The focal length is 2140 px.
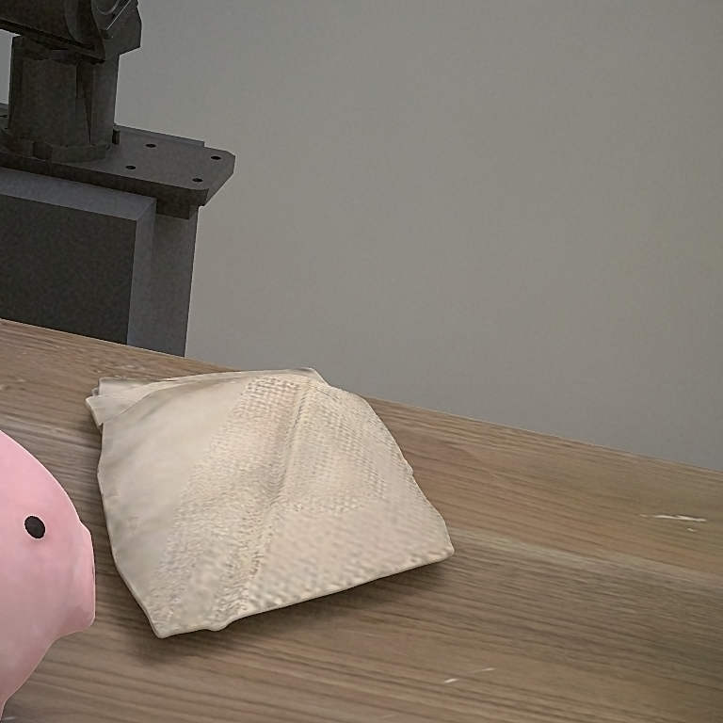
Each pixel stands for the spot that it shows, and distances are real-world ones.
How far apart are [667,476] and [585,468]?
0.127 ft

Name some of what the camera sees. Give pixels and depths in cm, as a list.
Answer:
- folded beige cloth (294, 446): 91.3 cm

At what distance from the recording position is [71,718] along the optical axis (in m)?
0.77

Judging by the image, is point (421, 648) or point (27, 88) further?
point (27, 88)

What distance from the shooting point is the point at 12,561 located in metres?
0.69

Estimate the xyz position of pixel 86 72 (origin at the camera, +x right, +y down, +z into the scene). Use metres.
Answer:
(-0.156, -0.164, 1.215)

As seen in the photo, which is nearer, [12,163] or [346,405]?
[346,405]

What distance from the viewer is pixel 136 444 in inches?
35.87

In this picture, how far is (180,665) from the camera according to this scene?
80.5 centimetres

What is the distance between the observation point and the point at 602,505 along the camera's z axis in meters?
0.96

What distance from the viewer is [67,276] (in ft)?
3.98

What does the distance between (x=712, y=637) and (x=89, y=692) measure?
0.26m

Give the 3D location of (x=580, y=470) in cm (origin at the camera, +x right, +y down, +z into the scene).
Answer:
(10.1, 5.0, 98.4)

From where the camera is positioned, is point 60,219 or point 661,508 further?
point 60,219

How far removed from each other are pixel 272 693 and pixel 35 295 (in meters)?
0.48

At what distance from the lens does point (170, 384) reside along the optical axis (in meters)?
0.98

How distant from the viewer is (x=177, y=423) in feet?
3.02

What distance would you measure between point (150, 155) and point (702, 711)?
56.4 cm
